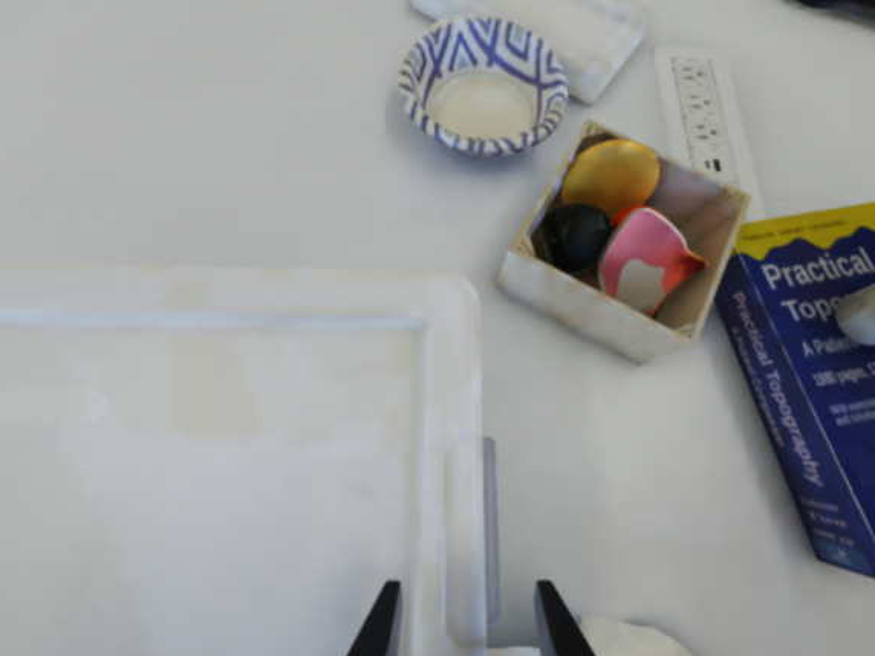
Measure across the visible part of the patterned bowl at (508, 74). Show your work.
Actual size ≈ 14.8 cm
Edges: (397, 84), (567, 84)
Size in pixels = 567 − 397 = 170 px
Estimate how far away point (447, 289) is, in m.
0.145
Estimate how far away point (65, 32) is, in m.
0.345
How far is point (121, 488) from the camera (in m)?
0.125
